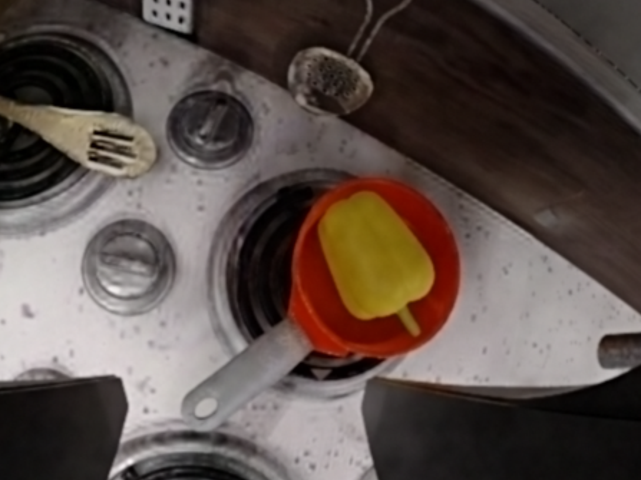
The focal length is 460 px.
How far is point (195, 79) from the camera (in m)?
0.281
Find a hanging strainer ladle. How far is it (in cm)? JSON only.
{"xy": [333, 103], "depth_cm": 25.7}
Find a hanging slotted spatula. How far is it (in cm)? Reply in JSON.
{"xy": [148, 2], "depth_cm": 24.4}
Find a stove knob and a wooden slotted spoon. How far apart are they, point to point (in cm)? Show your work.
Stove knob: at (122, 265), depth ≈ 22.2 cm
Wooden slotted spoon: at (45, 122), depth ≈ 23.4 cm
Offset in the image plane ≈ 9.2 cm
Depth offset = 23.4 − 22.2 = 1.2 cm
Total distance = √(offset in the image plane² + depth offset²) = √(9.2² + 1.2²) = 9.3 cm
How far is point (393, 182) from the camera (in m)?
0.229
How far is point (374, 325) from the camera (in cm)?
23.5
